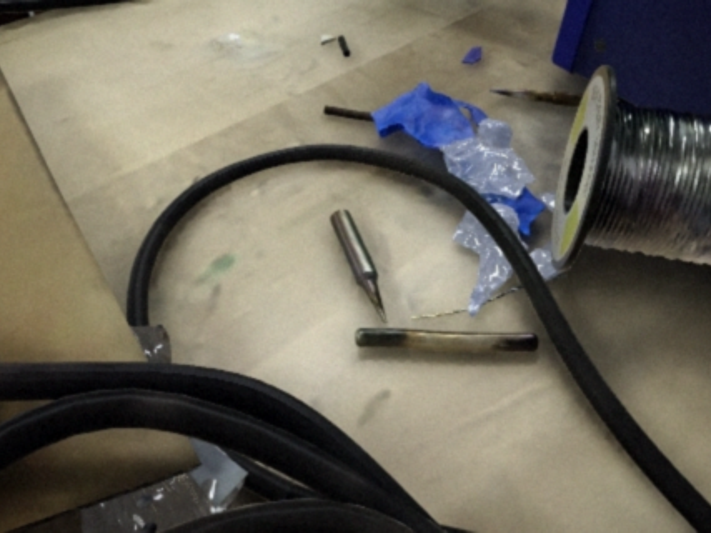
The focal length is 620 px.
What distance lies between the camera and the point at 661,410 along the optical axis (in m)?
0.15

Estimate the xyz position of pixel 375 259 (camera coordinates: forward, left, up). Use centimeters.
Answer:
(18.5, -0.6, 0.2)

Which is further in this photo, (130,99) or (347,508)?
(130,99)

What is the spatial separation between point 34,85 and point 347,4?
0.482 ft

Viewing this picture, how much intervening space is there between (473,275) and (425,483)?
0.215 feet

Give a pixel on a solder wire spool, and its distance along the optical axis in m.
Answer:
(648, 170), 0.150 m

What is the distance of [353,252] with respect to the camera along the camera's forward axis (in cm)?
17.8

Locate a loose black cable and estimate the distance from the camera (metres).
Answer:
(680, 497), 0.135 metres

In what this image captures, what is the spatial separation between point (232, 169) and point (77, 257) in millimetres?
71

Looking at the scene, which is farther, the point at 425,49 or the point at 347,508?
the point at 425,49

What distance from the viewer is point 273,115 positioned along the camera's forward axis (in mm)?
234

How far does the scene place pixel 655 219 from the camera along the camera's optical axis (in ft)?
0.50

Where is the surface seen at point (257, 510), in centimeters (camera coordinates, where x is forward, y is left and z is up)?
(8.9, 1.4, -3.5)

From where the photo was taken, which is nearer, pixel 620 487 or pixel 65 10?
pixel 620 487

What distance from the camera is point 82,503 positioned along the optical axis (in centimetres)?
10.2

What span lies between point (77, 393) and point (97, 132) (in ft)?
0.50

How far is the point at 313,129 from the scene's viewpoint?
0.23 meters

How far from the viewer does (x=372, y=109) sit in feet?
0.78

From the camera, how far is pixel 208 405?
0.10 meters

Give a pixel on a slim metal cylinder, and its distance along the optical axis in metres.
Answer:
(387,342), 0.159 metres

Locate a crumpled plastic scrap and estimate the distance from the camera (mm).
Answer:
[465, 152], 204 mm
